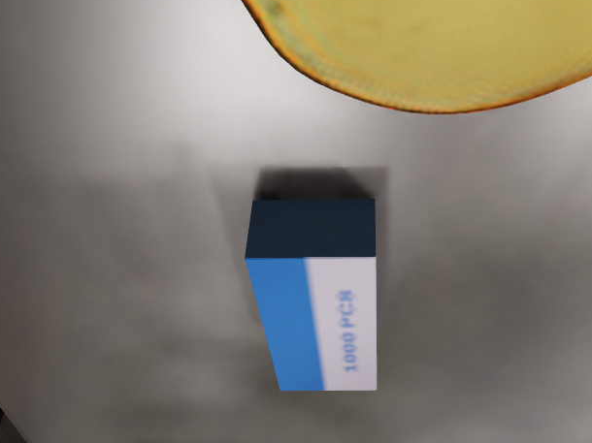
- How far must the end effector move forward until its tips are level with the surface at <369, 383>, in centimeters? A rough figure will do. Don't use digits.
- Eleven centimetres.
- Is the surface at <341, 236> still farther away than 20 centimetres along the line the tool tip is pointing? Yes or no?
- No.
